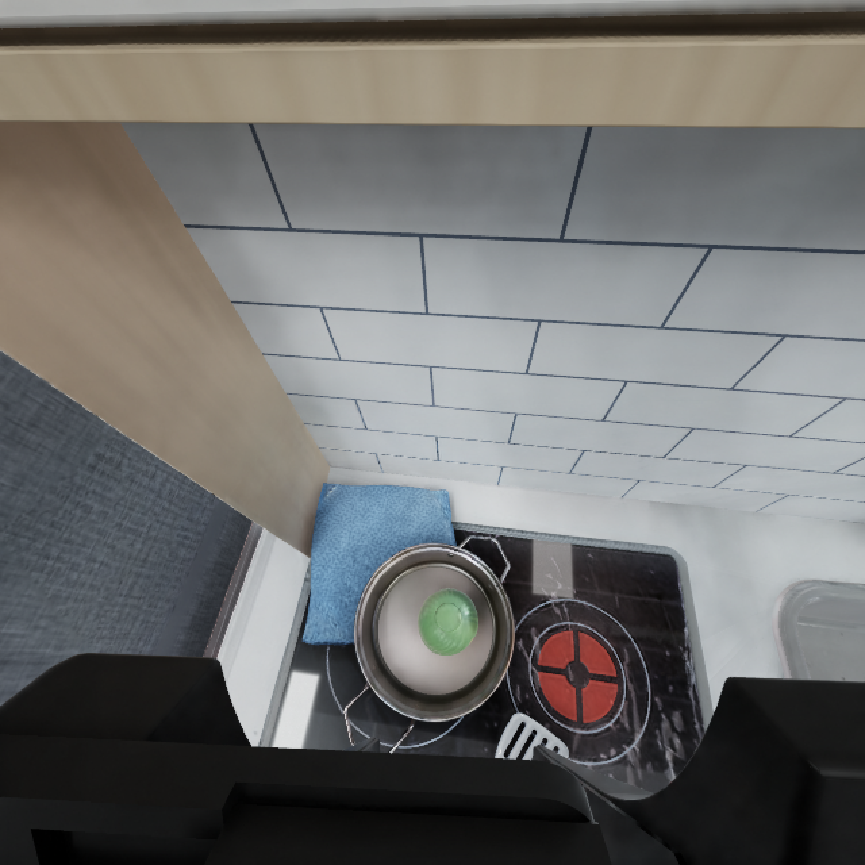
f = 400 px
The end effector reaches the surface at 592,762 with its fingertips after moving 8.3 cm right, 11.0 cm down and 9.1 cm forward.
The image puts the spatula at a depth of 23.6 cm.
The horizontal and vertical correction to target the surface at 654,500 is 16.1 cm right and 1.4 cm up.
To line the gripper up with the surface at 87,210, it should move 11.1 cm left and 17.1 cm up.
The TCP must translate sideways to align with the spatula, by 3.6 cm right.
